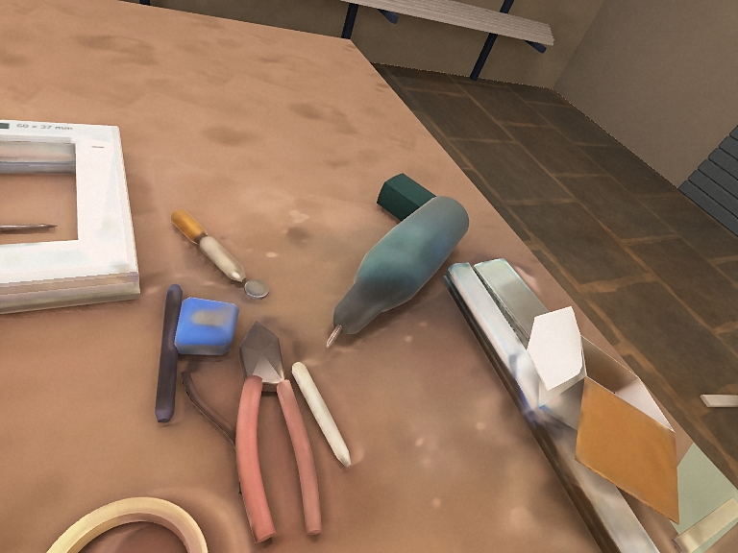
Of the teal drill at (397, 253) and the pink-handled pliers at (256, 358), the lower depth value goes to the pink-handled pliers.
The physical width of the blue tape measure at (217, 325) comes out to 49 mm.
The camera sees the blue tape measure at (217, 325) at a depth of 400 mm.
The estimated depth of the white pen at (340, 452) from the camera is 370 mm.
